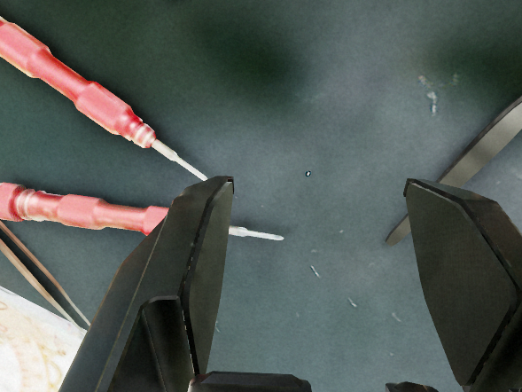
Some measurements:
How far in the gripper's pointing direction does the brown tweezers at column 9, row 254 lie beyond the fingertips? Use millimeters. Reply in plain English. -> Depth-wise, along the approach, the brown tweezers at column 9, row 254 lies in front of the fingers by 30 millimeters.
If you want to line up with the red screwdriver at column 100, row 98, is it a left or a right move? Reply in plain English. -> In this image, the red screwdriver at column 100, row 98 sits on the gripper's left.
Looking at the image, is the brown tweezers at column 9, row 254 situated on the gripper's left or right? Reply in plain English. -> To center on the brown tweezers at column 9, row 254, the arm must translate left.
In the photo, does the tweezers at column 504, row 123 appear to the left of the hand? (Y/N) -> N.
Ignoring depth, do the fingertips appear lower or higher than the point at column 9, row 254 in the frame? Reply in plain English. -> The fingertips are higher in the frame.
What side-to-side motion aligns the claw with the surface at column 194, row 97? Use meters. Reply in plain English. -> The left-right offset of the surface at column 194, row 97 with respect to the end effector is 0.047 meters to the left.
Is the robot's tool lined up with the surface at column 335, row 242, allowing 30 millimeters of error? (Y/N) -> N.
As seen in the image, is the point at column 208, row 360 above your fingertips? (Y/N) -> N.
